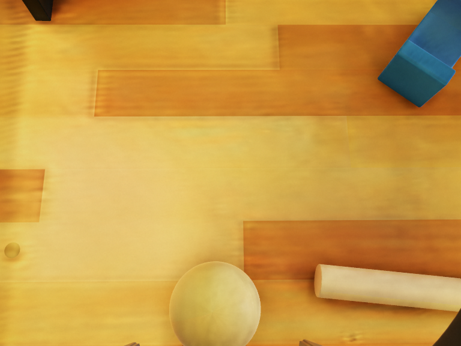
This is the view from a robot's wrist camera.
Question: Left or right: where is the light wooden rod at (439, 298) relative to the jaws?
Answer: right

Question: Work out where to send the fingers, relative to themselves, to reach the blue arch. Round it.
Answer: 10 centimetres right, 9 centimetres up and 9 centimetres forward, gripper frame.

Question: My fingers need to get to the spot at (356, 285). Left or right, up or down, forward or back, by how much each? Round it.
Answer: Go 6 centimetres right, 0 centimetres up and 3 centimetres forward.

Question: How far does the spot at (297, 167) sit to either side of the jaws? Round it.
Answer: Roughly 4 centimetres right for the spot at (297, 167).

Question: The spot at (302, 283) sideways from the fingers: how far? Round it.
Answer: Probably 4 centimetres right.

Question: How much do I need to move up or down, in my own frame, to center the gripper on the spot at (297, 167)? Round it.
Answer: A correction of 4 centimetres up.

Question: How far away along the pointing direction is the light wooden rod from the gripper fingertips? Round it.
Answer: Still 3 centimetres.

